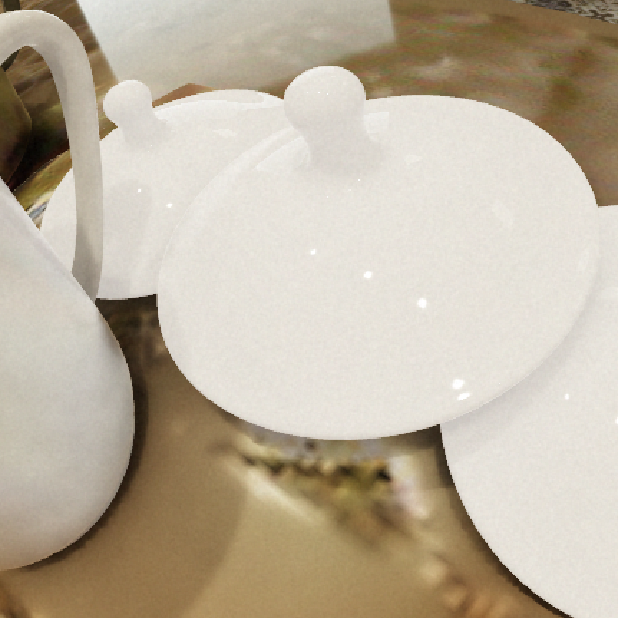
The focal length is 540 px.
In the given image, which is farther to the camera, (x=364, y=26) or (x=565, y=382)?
(x=364, y=26)

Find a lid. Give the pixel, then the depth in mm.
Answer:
(283, 271), 93 mm

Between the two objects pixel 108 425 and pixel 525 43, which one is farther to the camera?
pixel 525 43

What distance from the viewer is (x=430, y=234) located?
8.7 cm

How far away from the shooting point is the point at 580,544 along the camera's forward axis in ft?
0.244

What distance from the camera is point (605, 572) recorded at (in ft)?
0.233

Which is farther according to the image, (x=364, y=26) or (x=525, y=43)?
(x=364, y=26)

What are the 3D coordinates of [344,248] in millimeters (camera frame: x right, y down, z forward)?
(6, -10, 90)

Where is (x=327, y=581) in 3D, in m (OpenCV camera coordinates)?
(0.004, 0.053, 0.096)

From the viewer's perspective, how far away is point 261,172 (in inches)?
4.34

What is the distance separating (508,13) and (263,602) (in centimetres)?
24.8

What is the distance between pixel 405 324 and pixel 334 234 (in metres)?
0.020

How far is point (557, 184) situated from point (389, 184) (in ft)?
0.113

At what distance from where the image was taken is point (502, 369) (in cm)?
8.0

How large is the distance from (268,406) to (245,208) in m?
0.040

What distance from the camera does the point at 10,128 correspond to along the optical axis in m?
0.218

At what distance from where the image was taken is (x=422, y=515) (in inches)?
3.90

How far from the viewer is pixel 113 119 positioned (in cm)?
14.0
